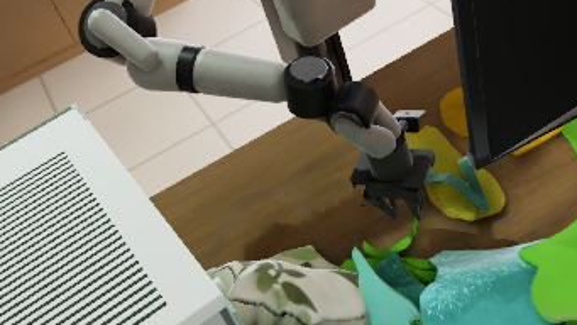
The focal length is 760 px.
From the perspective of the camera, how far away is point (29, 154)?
742 millimetres

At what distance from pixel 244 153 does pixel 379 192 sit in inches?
15.21

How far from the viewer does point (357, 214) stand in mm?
1144

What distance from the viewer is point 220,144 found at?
260.8 cm

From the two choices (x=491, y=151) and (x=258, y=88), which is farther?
(x=258, y=88)

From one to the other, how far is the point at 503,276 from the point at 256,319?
294mm

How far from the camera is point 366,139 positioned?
93.4 centimetres

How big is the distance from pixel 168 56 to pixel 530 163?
1.801ft

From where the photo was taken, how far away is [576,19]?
1.881 feet

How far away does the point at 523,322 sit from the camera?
0.844m

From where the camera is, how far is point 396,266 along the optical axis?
3.393ft

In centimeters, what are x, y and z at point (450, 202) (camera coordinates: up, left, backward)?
(-5.7, -23.6, -109.8)

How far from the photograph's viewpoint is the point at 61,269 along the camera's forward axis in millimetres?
609

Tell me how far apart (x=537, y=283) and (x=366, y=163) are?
27.3 cm

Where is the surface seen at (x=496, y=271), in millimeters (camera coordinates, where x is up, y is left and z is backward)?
(-130, -248, -902)

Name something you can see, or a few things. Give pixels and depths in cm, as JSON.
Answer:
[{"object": "large teal glitter sheet", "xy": [462, 319], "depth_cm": 86.4}, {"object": "folded green sheet", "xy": [574, 276], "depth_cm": 85.6}]

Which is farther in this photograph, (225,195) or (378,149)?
(225,195)

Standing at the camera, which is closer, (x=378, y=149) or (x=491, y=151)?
(x=491, y=151)
